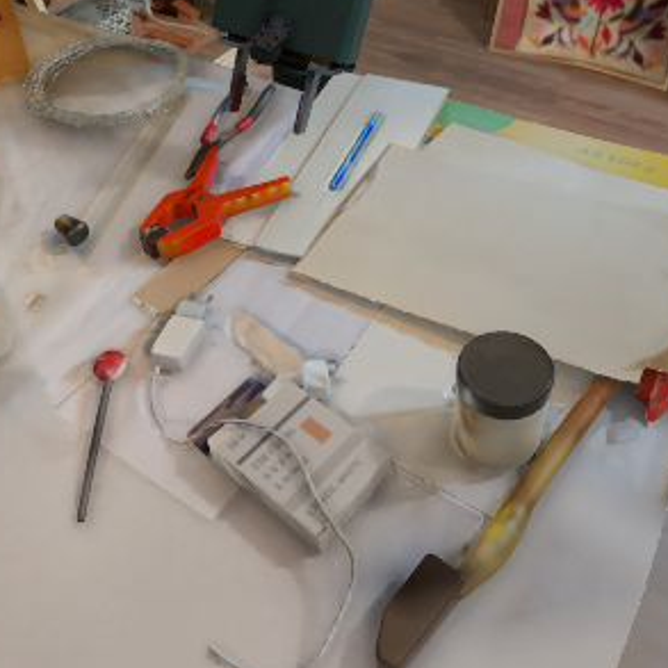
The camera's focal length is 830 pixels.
Need the farther of the white charger @ (x=172, y=345) and the orange spring clamp @ (x=174, y=204) from the camera. Format: JSON -> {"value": "orange spring clamp"}
How much distance lies between the white paper sheets @ (x=432, y=229) and the spot at pixel (x=192, y=174), point to point? Give it in centimeters. Format: JSON -> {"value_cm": 26.8}
Find the distance between the hammer @ (x=427, y=598) and the camera. Give it in centimeters. Format: JSON -> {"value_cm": 56.9}
What's the camera's distance to the spot at pixel (x=370, y=397)? Give it in centimeters. Format: JSON -> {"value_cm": 69.2}
